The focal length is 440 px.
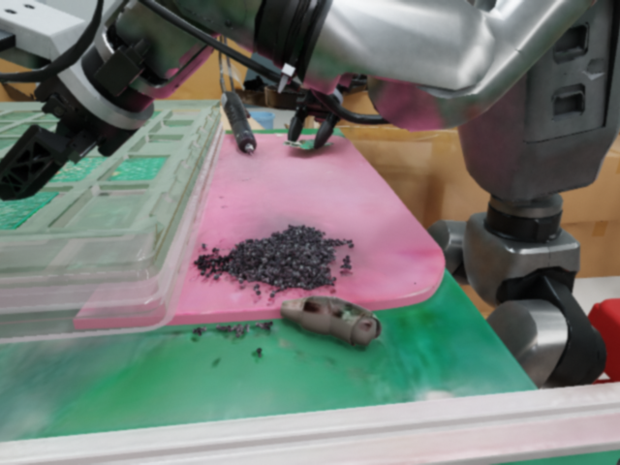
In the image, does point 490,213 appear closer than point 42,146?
No

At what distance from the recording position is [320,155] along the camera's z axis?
752mm

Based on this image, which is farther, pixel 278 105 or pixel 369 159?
pixel 278 105

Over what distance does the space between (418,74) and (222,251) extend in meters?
0.263

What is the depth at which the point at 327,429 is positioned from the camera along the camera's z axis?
0.246 meters

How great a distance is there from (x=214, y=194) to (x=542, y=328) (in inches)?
16.43

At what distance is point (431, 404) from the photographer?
262mm

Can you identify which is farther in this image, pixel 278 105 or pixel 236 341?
pixel 278 105

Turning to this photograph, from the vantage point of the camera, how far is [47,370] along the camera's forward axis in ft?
0.969

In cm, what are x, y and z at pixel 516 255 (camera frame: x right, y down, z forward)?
(24.6, 2.7, 51.7)

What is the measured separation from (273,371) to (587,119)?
38.0 cm

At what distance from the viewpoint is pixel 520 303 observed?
0.492 meters

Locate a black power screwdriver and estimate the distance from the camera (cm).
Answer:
[242, 126], 76.9 cm

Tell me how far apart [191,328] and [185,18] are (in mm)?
213

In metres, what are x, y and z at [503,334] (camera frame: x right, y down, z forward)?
(0.217, 0.115, 0.489)

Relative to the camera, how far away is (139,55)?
0.262 m

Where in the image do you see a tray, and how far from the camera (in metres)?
[94, 239], 0.293 metres

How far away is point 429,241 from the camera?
1.476 feet

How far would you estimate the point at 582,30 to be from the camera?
39.1 centimetres
